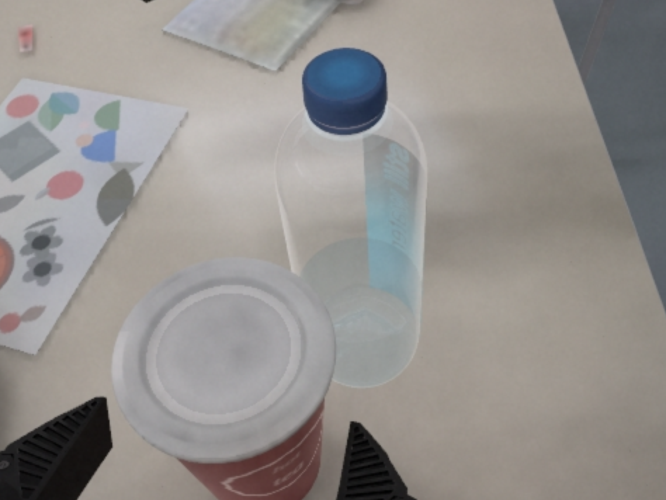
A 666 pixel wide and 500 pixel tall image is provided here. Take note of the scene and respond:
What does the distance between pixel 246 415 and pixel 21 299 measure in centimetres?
24.6

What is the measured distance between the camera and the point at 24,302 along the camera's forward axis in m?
0.486

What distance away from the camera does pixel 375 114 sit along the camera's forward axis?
28.9cm

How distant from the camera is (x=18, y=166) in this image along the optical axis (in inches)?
21.84

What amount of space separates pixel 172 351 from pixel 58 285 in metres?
0.201

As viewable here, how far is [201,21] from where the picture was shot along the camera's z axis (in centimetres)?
63.1

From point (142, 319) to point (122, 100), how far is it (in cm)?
30.5

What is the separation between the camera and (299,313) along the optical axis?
326 mm

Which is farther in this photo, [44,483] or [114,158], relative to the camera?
[114,158]

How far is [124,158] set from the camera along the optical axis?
55.3cm

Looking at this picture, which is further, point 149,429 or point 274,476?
point 274,476

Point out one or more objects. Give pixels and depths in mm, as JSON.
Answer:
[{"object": "colourful patterned sheet", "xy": [68, 148], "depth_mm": 562}, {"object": "clear water bottle", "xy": [353, 246], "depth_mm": 321}, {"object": "flat square package", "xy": [229, 9], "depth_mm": 634}]

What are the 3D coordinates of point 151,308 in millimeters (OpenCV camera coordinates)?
(-77, 25, 332)

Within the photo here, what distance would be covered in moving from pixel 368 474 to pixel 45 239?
12.17 inches

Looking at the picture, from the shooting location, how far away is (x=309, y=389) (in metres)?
0.306

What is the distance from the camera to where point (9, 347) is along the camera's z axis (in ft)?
1.538

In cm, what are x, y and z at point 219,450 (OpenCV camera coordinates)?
(-4.2, 7.5, 29.5)

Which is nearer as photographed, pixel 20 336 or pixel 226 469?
pixel 226 469
